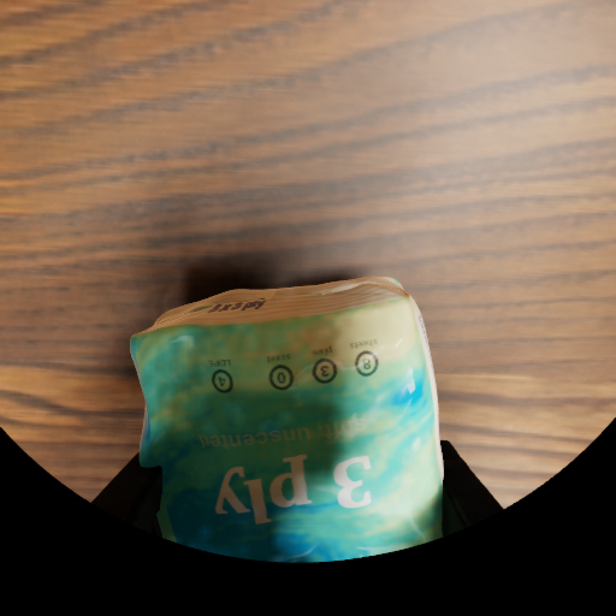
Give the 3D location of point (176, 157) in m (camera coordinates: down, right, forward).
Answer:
(-0.037, -0.033, 0.125)

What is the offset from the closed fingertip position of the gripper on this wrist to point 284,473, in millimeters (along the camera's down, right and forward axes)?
(-4, -3, -23)

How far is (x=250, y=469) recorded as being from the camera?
0.297 feet

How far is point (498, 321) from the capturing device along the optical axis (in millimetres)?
135

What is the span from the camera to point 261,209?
0.420 feet

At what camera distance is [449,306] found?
13.4cm

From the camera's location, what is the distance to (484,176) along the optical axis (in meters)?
0.126

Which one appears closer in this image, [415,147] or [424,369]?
[424,369]

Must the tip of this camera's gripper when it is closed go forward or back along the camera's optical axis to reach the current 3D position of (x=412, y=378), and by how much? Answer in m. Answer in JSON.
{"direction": "back", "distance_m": 0.027}

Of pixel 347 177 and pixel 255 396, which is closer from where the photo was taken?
pixel 255 396

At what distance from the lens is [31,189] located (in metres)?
0.127

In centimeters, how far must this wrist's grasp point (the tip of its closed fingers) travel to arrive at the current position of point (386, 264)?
5.3

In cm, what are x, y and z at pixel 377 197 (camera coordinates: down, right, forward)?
(-2.8, 1.7, 12.7)

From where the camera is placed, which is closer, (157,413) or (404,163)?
(157,413)

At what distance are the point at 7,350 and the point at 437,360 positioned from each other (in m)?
0.117

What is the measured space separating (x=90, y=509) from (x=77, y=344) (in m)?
0.133

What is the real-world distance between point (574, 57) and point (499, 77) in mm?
18

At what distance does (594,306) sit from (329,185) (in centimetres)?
7.7

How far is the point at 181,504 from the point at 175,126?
0.087 m

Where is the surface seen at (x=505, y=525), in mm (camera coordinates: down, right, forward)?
(7, 6, 16)

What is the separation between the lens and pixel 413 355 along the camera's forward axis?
0.283 feet

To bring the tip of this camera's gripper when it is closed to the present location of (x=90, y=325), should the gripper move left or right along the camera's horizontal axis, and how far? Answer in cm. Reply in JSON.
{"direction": "left", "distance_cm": 5.7}

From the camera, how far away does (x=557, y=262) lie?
13.1 centimetres

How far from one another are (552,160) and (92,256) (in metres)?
0.119

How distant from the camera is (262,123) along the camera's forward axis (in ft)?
0.404
